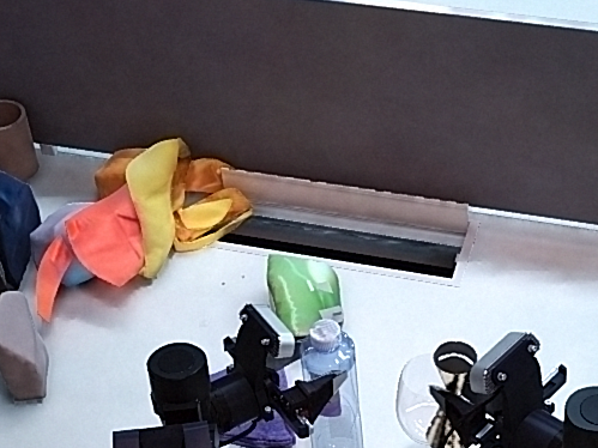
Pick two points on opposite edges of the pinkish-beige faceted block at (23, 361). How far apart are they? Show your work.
Physical size ~ 14.3 cm
Edge pixels: (10, 291), (31, 400)
Size in pixels = sqrt((31 - 10)**2 + (400 - 291)**2) = 111 px
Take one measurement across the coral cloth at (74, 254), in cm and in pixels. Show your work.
Physical size ~ 16.1 cm
Edge pixels: (37, 273), (139, 222)
Size in pixels = sqrt((139 - 37)**2 + (273 - 222)**2) = 114 px
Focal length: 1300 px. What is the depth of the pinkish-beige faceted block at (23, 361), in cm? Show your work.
Depth = focal length * physical size / size in pixels = 1300 * 14.3 / 111 = 167.5 cm
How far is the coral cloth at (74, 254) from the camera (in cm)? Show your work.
Depth = focal length * physical size / size in pixels = 1300 * 16.1 / 114 = 183.6 cm
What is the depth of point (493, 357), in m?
1.187
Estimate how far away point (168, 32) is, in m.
1.808
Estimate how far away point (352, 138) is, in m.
1.856
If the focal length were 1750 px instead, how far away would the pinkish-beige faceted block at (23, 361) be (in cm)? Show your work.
Depth = focal length * physical size / size in pixels = 1750 * 14.3 / 111 = 225.5 cm
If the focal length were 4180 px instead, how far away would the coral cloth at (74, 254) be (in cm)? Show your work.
Depth = focal length * physical size / size in pixels = 4180 * 16.1 / 114 = 590.3 cm
